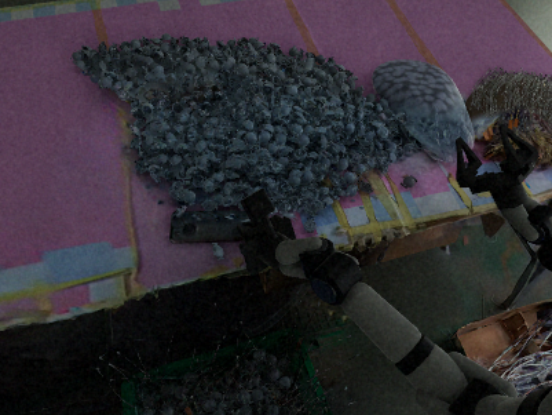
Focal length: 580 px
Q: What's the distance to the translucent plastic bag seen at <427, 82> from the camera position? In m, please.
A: 1.3
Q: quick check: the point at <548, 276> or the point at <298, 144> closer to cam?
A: point at <298, 144>
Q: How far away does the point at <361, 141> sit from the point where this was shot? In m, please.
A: 1.2
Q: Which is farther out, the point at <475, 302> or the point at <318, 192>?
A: point at <475, 302>
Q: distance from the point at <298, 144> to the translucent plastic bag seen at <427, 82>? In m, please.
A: 0.3
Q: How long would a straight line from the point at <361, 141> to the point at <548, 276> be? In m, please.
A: 1.1
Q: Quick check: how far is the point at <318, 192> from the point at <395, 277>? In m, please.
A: 0.8
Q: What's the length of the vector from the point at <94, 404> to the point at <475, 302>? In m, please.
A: 1.2
